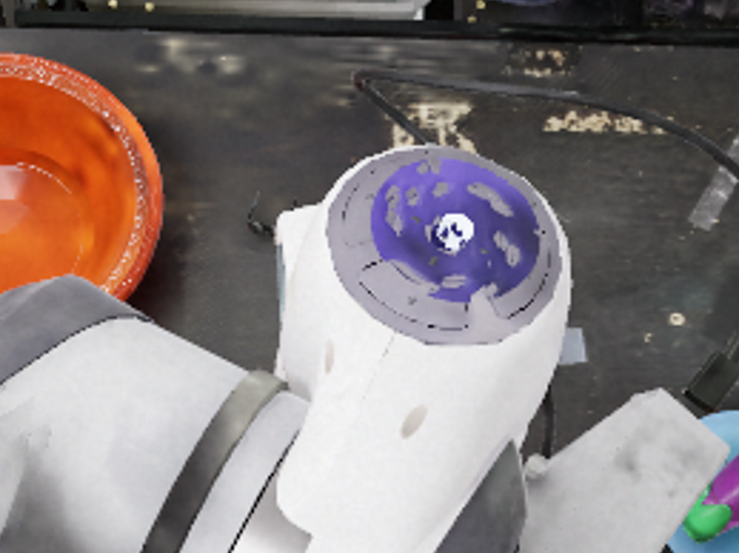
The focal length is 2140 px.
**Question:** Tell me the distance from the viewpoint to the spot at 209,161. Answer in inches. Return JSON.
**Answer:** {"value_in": 47.1}

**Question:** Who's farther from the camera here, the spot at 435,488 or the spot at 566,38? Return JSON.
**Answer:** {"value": "spot at 566,38"}

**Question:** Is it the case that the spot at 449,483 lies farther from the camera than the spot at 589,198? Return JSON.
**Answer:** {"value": false}

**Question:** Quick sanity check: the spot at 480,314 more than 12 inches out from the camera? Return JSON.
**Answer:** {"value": true}

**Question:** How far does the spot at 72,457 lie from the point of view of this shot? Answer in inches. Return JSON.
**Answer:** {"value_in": 24.0}

